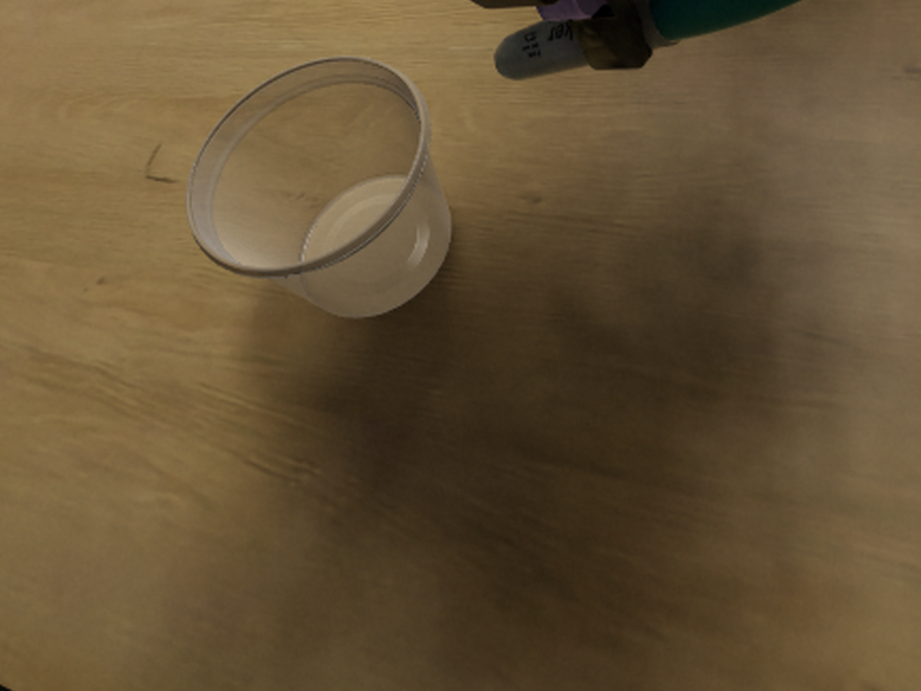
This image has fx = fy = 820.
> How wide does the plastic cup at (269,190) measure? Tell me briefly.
From the image, the width of the plastic cup at (269,190) is estimated at 4.8 in.
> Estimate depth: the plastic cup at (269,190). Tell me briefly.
The estimated depth of the plastic cup at (269,190) from the camera is 16.2 in.
